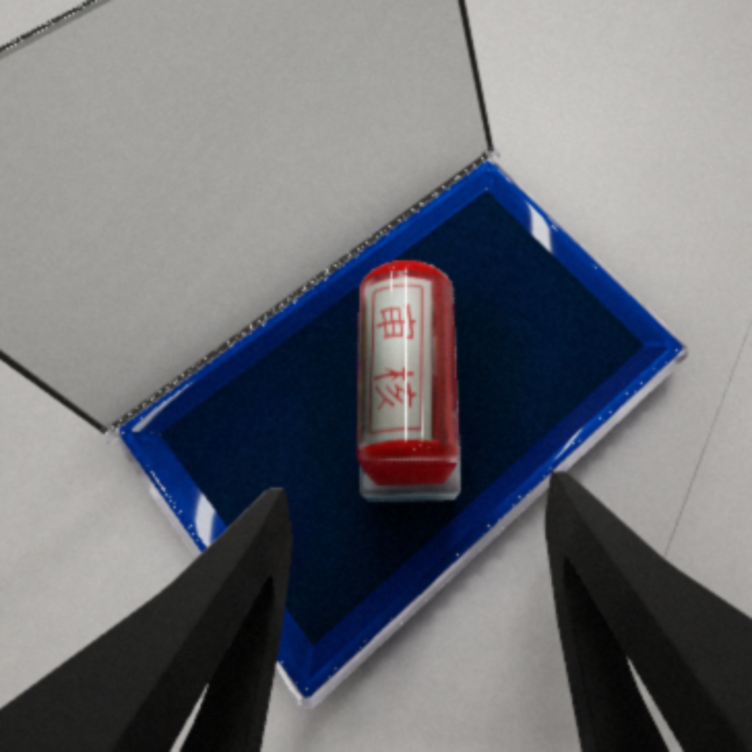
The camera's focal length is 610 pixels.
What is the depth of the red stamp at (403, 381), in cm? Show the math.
Real size: about 1.9 cm
Endpoints: (357, 381), (456, 381)
Size in pixels = 456 - 357 = 99 px
Depth = focal length * real size / size in pixels = 610 * 1.9 / 99 = 11.7 cm
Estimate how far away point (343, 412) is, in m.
0.164
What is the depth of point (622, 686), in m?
0.091
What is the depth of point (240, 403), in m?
0.164
